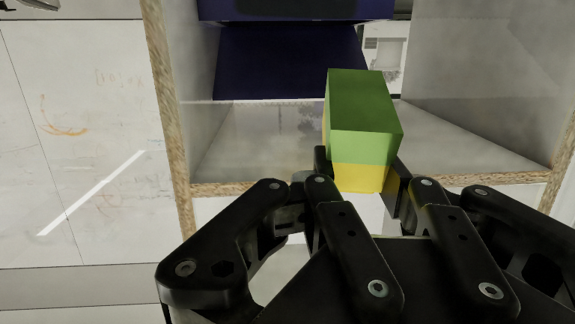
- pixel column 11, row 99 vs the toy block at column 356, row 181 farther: pixel column 11, row 99
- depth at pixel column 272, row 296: 0.487 m
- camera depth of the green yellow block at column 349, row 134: 0.130 m
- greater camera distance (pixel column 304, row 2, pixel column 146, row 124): pixel column 146, row 124
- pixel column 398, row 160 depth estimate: 0.143 m
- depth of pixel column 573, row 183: 1.142 m
